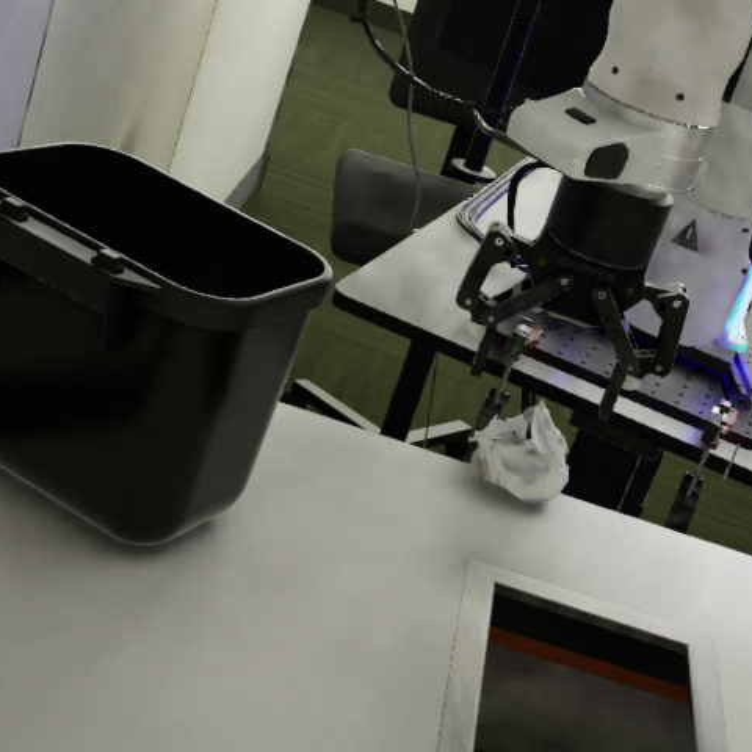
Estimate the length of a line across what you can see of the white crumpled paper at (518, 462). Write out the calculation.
True size ≈ 5.8 cm
Edge pixels: (505, 421), (532, 502)
Size in pixels = √((532 - 505)² + (502 - 421)²) = 85 px
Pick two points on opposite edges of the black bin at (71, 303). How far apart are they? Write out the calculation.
True size ≈ 19.6 cm
Edge pixels: (26, 482), (178, 178)
Size in pixels = √((178 - 26)² + (482 - 178)²) = 340 px
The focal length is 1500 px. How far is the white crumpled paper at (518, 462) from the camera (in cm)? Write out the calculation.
Distance from the camera = focal length × true size / size in pixels = 1500 × 5.8 / 85 = 102.4 cm
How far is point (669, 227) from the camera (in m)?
1.522
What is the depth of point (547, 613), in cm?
94.7
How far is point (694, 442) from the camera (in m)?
1.441
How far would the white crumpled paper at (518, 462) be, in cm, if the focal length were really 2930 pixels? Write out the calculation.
Distance from the camera = focal length × true size / size in pixels = 2930 × 5.8 / 85 = 199.9 cm
